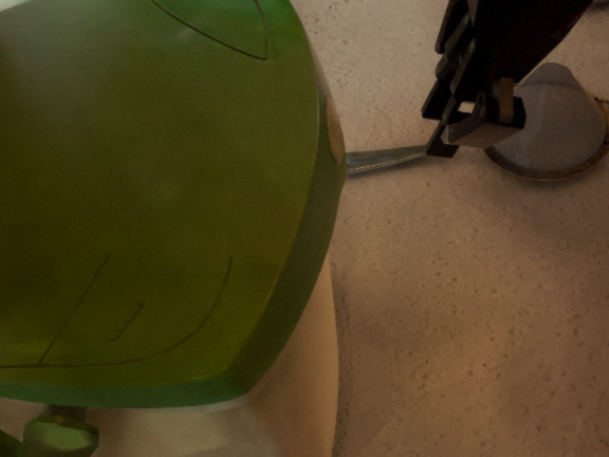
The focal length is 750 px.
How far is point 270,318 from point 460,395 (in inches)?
9.14

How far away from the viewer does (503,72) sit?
459 millimetres

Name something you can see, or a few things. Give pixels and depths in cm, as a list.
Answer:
- grey mesh strainer (586, 126): 53.4 cm

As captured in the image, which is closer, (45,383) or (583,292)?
(45,383)

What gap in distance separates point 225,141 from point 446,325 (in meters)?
0.241

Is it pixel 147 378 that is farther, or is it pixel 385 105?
pixel 385 105

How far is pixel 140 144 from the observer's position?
312 millimetres

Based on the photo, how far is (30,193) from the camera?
302mm

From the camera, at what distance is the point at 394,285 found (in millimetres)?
520

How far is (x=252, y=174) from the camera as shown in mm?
297

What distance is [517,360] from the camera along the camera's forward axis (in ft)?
1.516

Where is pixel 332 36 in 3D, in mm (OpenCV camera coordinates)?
(27, -187, 727)

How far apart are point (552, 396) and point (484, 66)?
207 mm

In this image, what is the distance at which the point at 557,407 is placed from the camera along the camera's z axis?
0.437 meters

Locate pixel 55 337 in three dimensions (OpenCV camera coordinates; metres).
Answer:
(-0.086, 0.038, 0.257)

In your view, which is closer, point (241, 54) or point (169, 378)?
point (169, 378)

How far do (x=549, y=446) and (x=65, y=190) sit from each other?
29.9 centimetres

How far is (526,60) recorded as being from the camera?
0.457 meters
